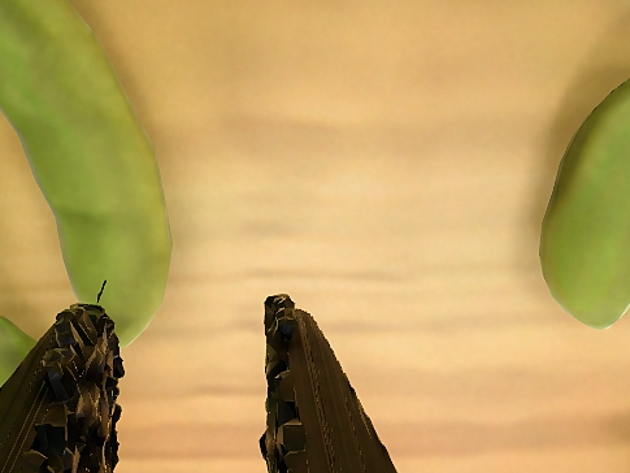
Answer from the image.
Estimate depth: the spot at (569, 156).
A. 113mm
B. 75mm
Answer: A.
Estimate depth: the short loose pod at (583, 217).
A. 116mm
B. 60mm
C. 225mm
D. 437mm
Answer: A.
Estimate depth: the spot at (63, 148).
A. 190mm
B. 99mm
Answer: B.
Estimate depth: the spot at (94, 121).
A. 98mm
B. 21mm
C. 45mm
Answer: A.
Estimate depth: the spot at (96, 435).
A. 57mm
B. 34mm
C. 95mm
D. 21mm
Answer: C.
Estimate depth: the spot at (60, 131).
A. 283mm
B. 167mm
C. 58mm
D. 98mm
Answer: D.
